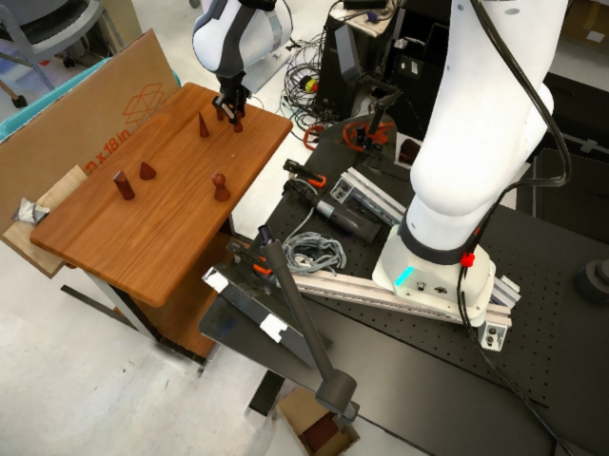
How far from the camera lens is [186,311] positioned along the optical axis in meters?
1.508

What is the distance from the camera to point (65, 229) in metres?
0.872

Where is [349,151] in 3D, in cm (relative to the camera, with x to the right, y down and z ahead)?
(12.0, -20.3, 106.0)

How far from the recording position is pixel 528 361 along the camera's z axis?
30.03 inches

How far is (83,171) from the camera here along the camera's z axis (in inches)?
37.73

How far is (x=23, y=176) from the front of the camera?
2.761 ft

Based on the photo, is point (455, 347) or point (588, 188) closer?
point (455, 347)

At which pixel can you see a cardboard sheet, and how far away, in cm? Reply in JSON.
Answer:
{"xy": [106, 104], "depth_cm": 96.8}

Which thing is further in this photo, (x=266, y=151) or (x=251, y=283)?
(x=266, y=151)

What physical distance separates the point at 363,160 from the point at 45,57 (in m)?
1.549

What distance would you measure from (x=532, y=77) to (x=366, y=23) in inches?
60.09

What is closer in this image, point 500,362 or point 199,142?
point 500,362

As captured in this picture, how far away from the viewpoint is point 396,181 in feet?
3.310

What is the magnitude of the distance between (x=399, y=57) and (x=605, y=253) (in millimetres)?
1259

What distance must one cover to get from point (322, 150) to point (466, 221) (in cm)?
53.0

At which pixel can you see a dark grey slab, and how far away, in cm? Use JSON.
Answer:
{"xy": [247, 303], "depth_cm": 79.6}

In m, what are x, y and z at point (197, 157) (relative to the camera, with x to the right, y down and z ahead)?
(-0.268, -0.177, 1.003)

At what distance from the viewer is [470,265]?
672 mm

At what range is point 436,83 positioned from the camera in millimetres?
1831
